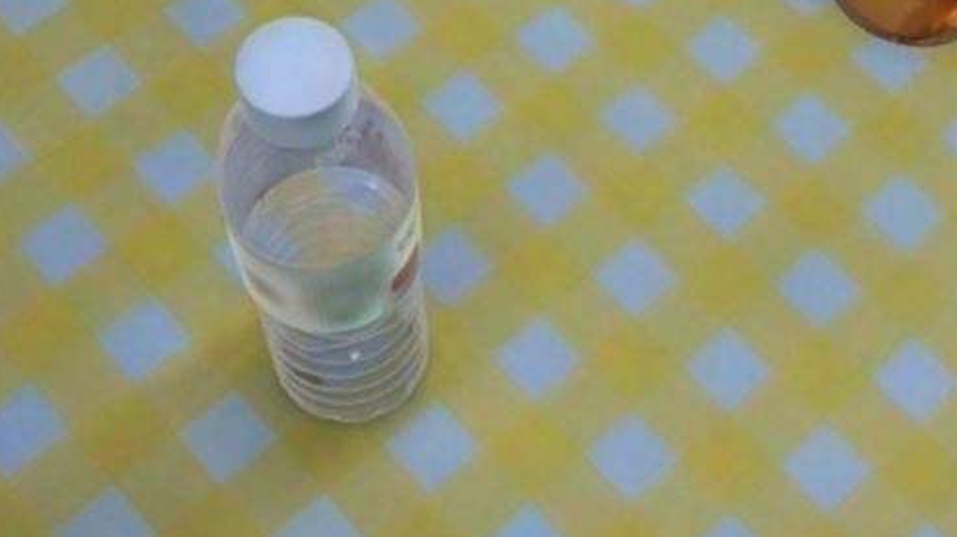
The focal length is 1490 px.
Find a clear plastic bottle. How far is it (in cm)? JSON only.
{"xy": [356, 357], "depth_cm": 51.8}
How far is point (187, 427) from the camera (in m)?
0.574
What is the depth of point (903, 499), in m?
0.589
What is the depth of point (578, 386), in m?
0.598
